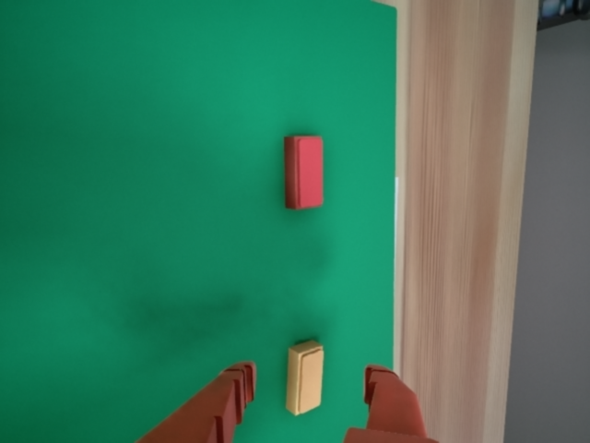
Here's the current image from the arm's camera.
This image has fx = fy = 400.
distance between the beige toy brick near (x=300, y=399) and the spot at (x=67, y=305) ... 11.4 centimetres.
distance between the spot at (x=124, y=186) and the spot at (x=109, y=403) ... 7.7 centimetres.
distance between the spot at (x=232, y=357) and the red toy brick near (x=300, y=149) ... 9.4 centimetres.
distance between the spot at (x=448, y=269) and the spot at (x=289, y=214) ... 17.6 centimetres.
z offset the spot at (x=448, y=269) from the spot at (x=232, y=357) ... 13.3 centimetres.
